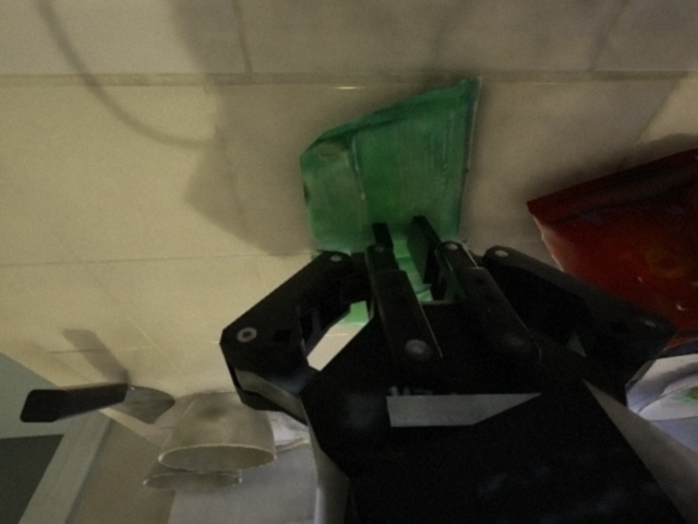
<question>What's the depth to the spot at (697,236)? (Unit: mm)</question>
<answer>141 mm</answer>
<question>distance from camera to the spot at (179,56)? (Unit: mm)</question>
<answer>123 mm</answer>
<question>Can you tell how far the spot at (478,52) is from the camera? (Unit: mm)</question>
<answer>130 mm</answer>
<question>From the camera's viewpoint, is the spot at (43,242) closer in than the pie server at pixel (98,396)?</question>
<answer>yes</answer>
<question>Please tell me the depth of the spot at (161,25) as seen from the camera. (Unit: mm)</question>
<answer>116 mm</answer>
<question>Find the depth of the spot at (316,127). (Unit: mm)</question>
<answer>148 mm</answer>
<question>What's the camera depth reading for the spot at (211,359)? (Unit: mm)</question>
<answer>304 mm</answer>
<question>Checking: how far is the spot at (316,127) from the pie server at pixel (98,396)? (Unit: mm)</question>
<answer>285 mm</answer>
